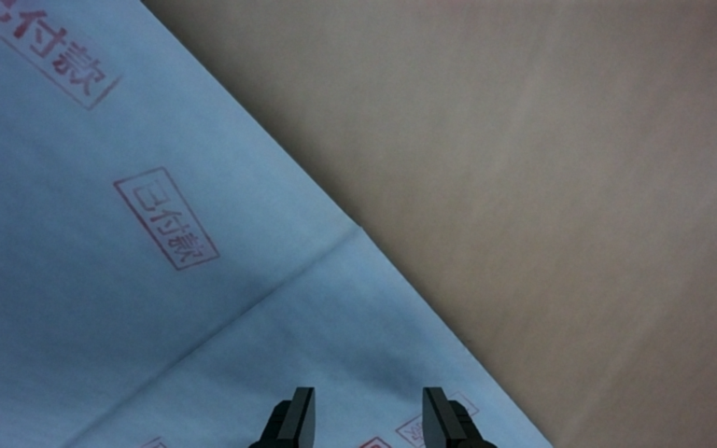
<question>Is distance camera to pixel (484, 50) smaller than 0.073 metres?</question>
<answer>no</answer>
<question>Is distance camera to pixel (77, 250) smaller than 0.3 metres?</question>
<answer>yes</answer>
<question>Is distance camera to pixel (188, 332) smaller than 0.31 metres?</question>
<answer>yes</answer>
